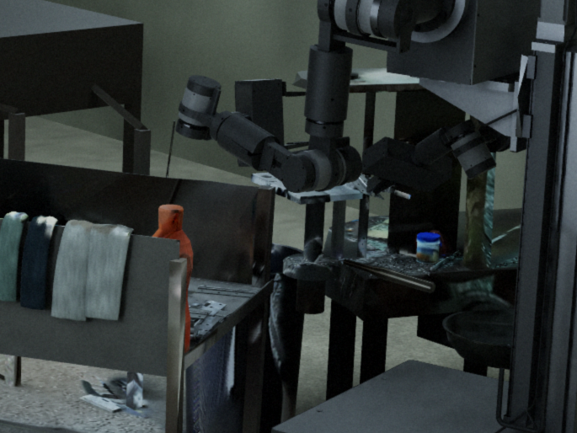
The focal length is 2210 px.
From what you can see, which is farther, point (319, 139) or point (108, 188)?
point (108, 188)

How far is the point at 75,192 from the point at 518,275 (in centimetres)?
106.5

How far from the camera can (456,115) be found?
4.775 meters

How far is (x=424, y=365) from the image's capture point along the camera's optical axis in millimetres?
4494

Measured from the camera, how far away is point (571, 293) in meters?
3.958

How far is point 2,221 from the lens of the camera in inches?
156.38

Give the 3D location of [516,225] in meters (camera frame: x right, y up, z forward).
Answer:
(0.528, -0.020, 5.125)

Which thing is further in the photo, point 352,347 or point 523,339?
point 352,347

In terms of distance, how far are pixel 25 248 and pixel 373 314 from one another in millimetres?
953

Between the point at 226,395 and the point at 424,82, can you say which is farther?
the point at 226,395

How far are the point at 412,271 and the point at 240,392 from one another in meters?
0.478

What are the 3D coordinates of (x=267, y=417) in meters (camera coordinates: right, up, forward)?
(-0.046, -0.443, 4.874)

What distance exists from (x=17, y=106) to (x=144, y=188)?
855 millimetres

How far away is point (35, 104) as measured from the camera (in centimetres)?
533.1

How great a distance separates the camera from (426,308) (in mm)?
4696

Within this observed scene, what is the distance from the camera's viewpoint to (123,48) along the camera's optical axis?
5.486 meters

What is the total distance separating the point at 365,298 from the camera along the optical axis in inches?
182.14
